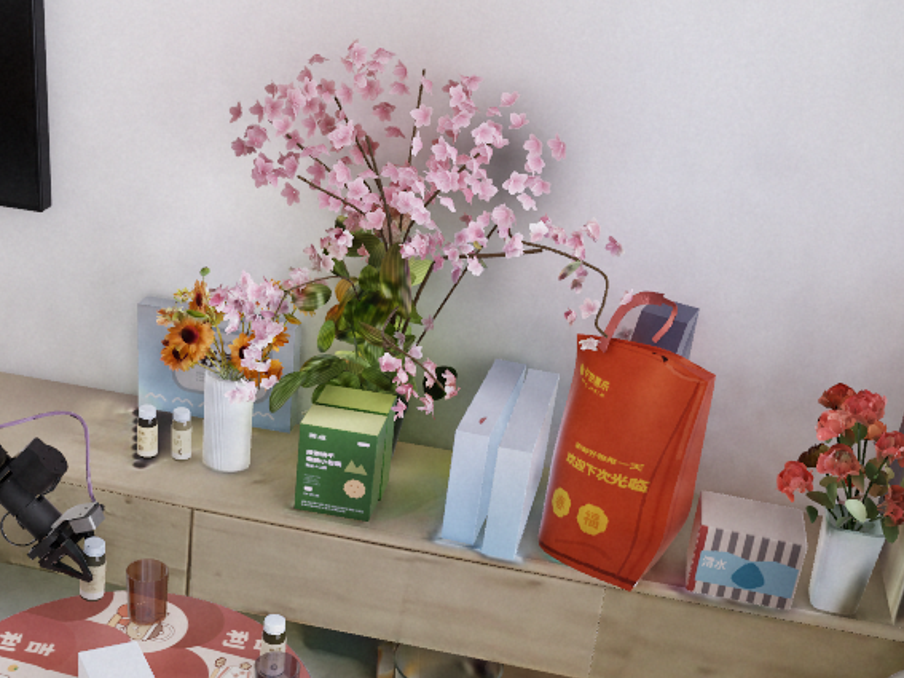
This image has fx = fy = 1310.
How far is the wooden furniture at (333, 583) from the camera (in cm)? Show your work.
Real span ~ 79.6 cm
Endpoints: (191, 557), (595, 633)
Apparent span = sqrt((595 - 191)**2 + (633 - 557)**2) = 411 px
Depth = focal length * real span / apparent span = 1310 * 79.6 / 411 = 253.7 cm
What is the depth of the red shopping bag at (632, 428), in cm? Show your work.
Real span ~ 52.1 cm
Endpoints: (602, 580), (659, 293)
Apparent span = sqrt((659 - 602)**2 + (580 - 293)**2) = 293 px
Depth = focal length * real span / apparent span = 1310 * 52.1 / 293 = 232.9 cm
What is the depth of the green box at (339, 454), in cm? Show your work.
Real span ~ 20.0 cm
Endpoints: (333, 514), (345, 410)
Apparent span = sqrt((345 - 333)**2 + (514 - 410)**2) = 105 px
Depth = focal length * real span / apparent span = 1310 * 20.0 / 105 = 249.5 cm
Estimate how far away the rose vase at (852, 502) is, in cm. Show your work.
Real span ~ 21.5 cm
Endpoints: (784, 467), (899, 527)
Apparent span = sqrt((899 - 784)**2 + (527 - 467)**2) = 130 px
Depth = focal length * real span / apparent span = 1310 * 21.5 / 130 = 216.7 cm
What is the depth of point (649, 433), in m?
2.277
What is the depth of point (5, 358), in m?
2.907
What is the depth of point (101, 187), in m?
2.677
